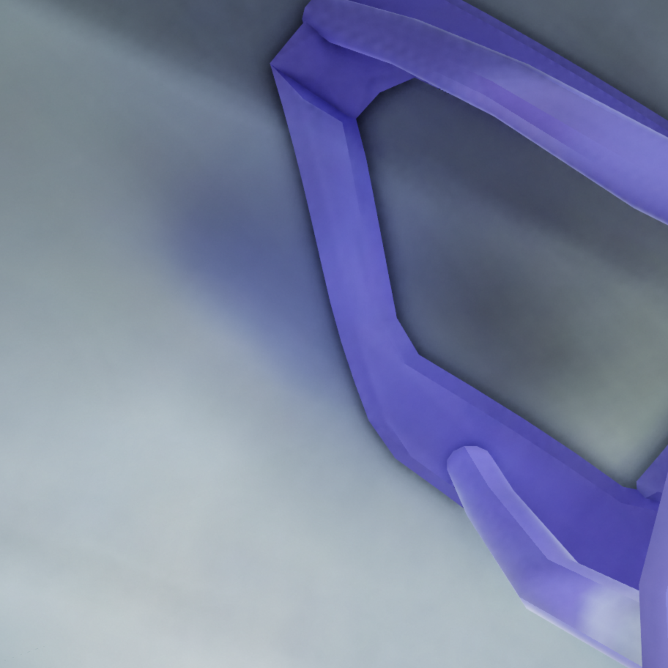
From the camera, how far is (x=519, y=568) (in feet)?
1.588

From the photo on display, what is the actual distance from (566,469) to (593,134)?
1.308 feet

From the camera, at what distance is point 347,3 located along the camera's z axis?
660 mm

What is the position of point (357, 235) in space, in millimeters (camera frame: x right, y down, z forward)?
(21, -85, 710)

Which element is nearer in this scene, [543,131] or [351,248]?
[543,131]

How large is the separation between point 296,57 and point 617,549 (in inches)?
21.06

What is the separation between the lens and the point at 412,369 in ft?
2.381

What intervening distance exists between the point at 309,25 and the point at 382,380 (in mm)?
308

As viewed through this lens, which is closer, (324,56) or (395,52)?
(395,52)

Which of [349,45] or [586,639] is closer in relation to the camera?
[586,639]

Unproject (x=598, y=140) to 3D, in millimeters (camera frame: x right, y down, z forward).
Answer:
(139, -102, 426)

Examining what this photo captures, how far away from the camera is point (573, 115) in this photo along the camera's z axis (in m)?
0.444

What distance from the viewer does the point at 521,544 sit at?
0.505m

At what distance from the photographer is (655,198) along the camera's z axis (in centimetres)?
39.4

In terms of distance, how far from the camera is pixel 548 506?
29.41 inches

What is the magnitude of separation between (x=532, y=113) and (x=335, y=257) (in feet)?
0.911

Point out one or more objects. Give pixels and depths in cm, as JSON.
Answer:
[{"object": "blue stool", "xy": [648, 579], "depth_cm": 31.1}]

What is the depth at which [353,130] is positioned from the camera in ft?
2.316
